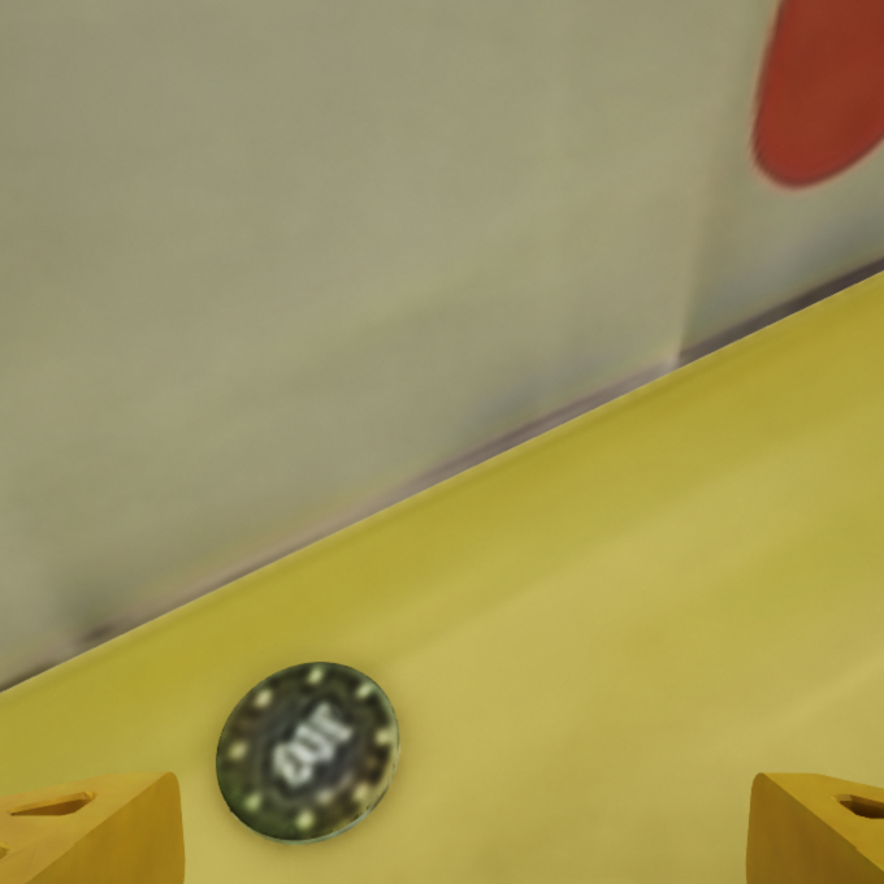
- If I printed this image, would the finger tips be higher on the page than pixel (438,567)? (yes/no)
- No
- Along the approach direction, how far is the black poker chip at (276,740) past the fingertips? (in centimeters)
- 9.8 cm
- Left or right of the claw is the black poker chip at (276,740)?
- Left
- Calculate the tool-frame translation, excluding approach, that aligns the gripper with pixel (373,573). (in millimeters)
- 23 mm to the left / 41 mm down
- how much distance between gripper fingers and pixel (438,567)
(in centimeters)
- 14.7 cm
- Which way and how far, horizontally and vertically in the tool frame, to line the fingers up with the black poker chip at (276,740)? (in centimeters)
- 4.1 cm to the left / 6.1 cm down
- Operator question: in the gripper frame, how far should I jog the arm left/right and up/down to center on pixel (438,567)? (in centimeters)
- 0.7 cm to the left / 4.0 cm down
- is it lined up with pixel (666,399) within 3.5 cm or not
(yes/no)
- No
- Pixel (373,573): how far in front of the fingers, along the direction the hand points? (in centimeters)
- 14.0 cm
